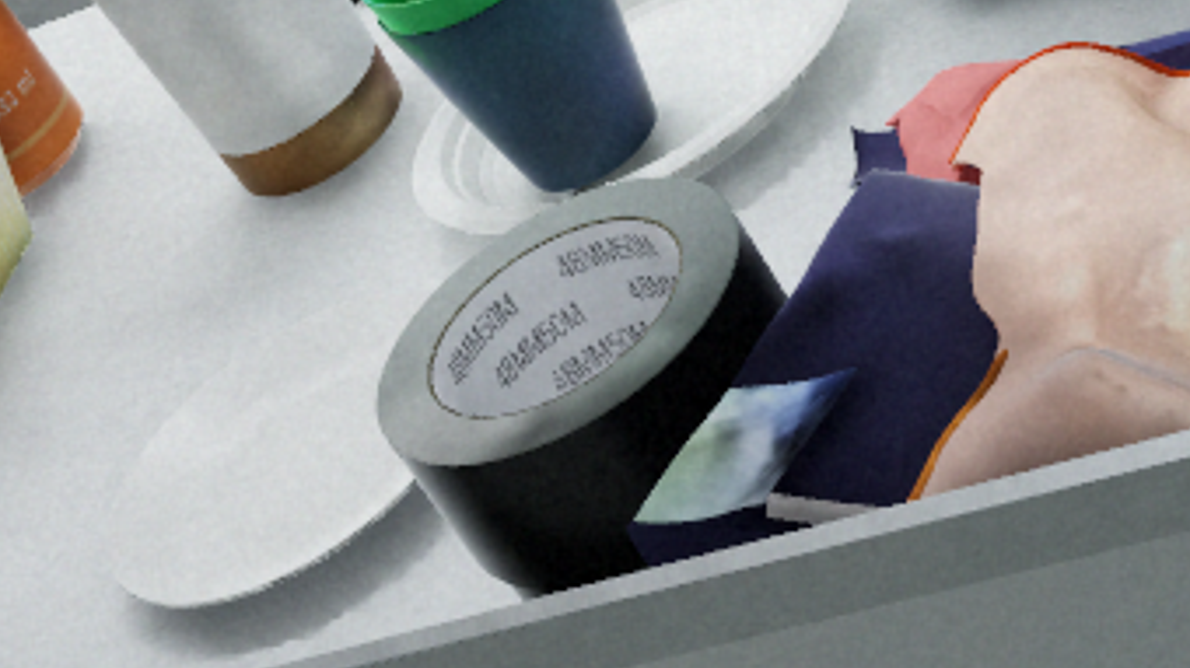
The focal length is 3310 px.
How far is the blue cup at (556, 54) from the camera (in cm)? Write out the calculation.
True span ~ 6.4 cm
Edge pixels: (465, 117), (621, 10)
Span in the image = sqrt((621 - 465)**2 + (117 - 10)**2) = 189 px
Depth = focal length * true span / span in the image = 3310 * 6.4 / 189 = 112.1 cm
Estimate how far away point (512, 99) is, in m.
1.109
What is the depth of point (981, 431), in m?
0.761
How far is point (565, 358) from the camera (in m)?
0.940
